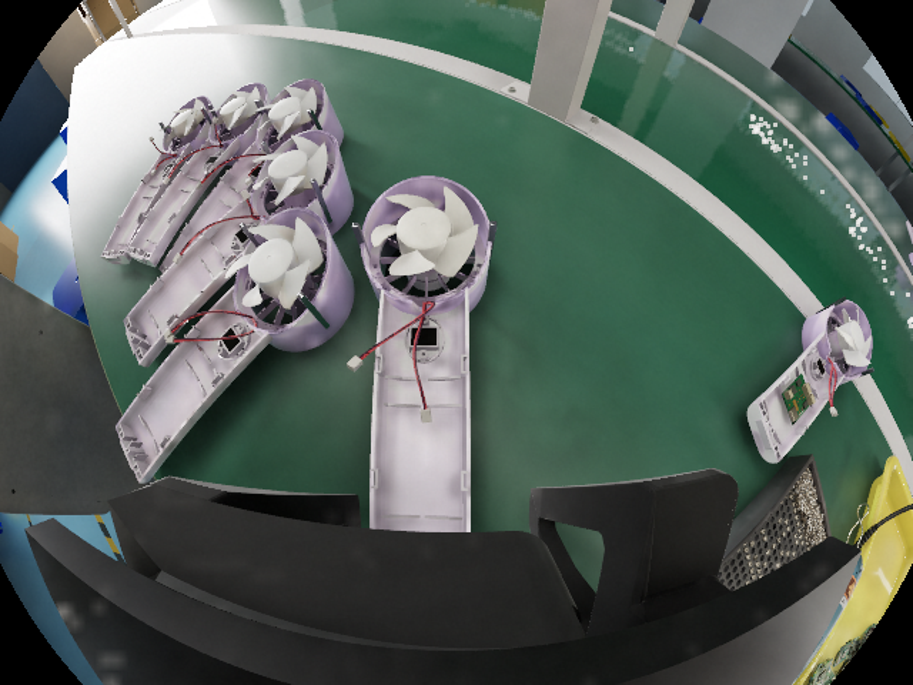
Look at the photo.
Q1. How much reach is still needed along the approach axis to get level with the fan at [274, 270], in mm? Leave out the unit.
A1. 25

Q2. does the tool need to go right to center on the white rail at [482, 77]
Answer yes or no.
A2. Yes

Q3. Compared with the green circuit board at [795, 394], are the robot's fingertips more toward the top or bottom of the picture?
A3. Bottom

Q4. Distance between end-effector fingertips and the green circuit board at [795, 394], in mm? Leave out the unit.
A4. 231

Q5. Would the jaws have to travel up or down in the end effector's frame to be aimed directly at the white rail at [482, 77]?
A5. up

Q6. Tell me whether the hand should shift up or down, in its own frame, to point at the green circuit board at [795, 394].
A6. up

